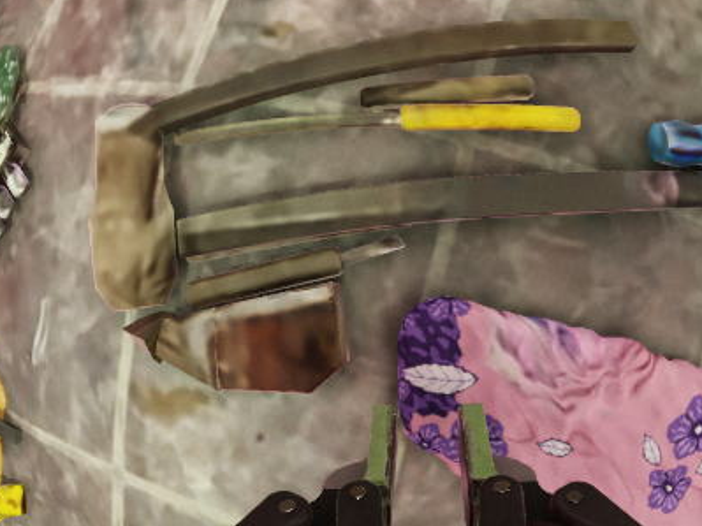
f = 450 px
> fingertips to the hammer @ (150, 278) under 200 mm? True or false?
true
> fingertips to the blue streaked cylinder @ (672, 143) under 70 mm? True or false?
false
> fingertips to the rusty block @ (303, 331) under 20 mm? True or false?
false
> fingertips to the short brown rod @ (419, 90) under 80 mm? True or false?
false
> fingertips to the surface at (197, 90) under 300 mm? True or false?
true
> fingertips to the surface at (681, 475) under 300 mm? True or false?
true
